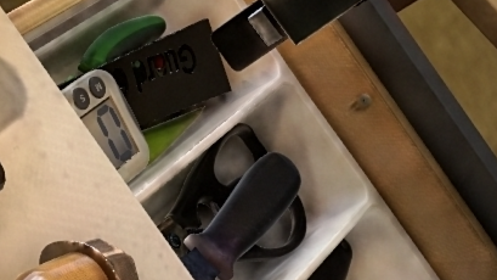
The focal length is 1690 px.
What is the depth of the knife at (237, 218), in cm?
91.3
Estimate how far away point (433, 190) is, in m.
1.027
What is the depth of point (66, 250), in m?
0.610
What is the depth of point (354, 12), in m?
1.025
